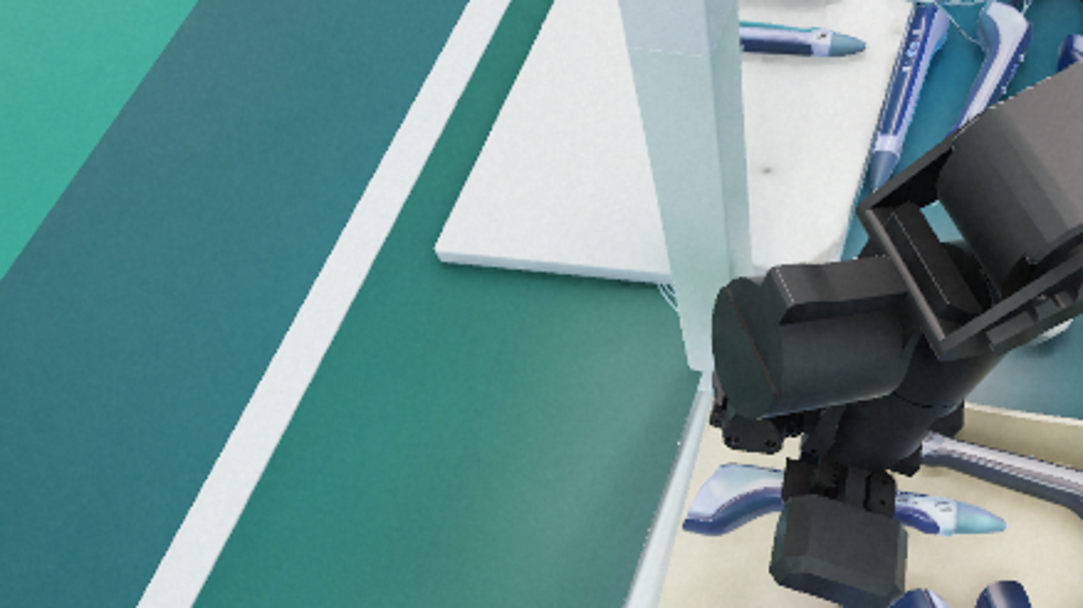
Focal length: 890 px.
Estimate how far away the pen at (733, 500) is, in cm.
52.9
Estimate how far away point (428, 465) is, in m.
0.668
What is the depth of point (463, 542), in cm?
63.7
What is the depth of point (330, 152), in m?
0.823
